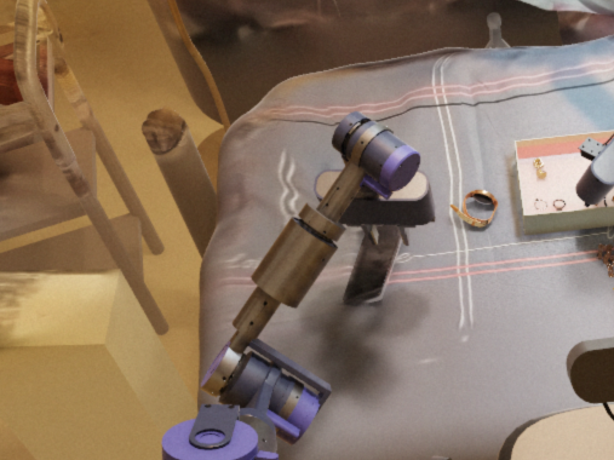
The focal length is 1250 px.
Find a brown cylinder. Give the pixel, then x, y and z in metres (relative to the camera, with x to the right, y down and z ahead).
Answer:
(184, 164), at (-0.227, -0.123, 2.323)

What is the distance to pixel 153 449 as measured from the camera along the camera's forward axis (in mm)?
2467

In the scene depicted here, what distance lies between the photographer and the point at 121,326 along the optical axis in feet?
7.289

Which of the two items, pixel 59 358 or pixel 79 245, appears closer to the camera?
pixel 59 358

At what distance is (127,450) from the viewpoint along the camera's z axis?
2481 millimetres

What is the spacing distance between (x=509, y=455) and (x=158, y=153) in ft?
4.306

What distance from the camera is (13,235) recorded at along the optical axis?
253.1 centimetres

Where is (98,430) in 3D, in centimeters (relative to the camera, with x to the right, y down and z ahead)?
(-39.9, 38.4, 241.5)

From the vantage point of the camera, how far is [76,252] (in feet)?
9.362

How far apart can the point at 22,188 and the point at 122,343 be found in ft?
1.707

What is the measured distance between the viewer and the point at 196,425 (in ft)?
4.053

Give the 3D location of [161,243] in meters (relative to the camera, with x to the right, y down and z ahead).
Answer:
(-0.347, 0.033, 2.998)

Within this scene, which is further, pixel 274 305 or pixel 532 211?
pixel 532 211

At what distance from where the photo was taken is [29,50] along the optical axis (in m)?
2.240

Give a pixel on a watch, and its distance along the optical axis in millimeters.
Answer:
(486, 199), 1999 millimeters

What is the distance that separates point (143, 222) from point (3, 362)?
29.20 inches

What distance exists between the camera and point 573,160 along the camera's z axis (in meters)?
2.029

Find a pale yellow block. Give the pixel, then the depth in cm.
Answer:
(87, 332), 215.8 cm

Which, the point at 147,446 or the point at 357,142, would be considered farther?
the point at 147,446

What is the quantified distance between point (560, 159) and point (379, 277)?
36.7 cm
